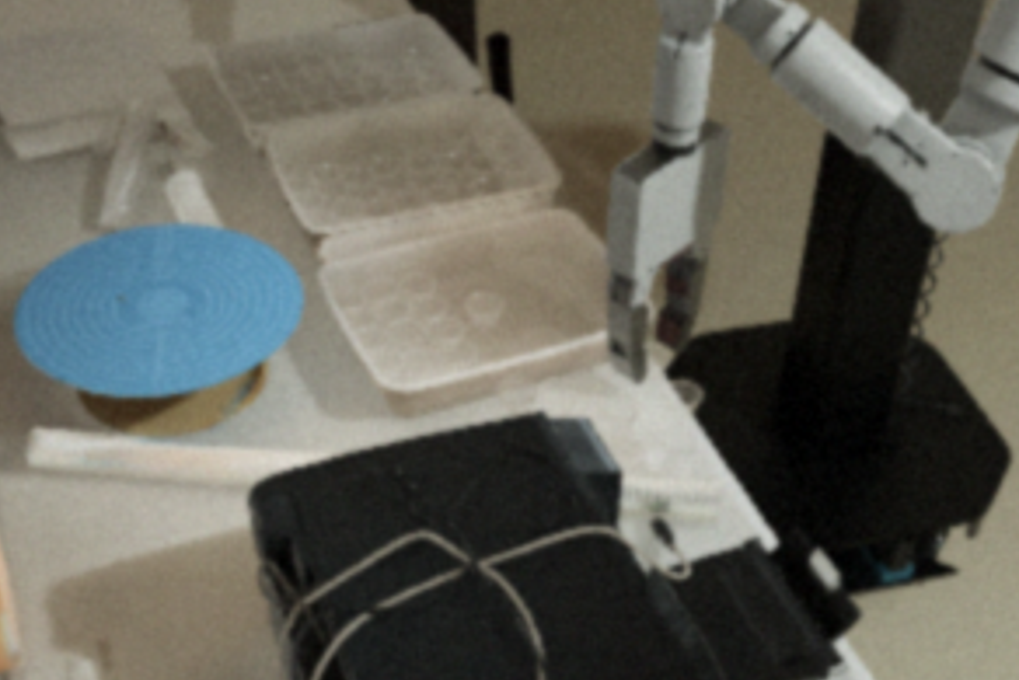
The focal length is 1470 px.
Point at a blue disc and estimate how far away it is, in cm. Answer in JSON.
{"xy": [193, 294], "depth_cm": 161.3}
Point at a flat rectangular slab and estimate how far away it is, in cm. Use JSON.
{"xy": [43, 88], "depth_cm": 207.1}
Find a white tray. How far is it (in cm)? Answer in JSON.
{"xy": [385, 36], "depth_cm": 220.5}
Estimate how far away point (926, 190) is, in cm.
144.6
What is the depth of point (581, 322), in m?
1.77
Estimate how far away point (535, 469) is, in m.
1.33
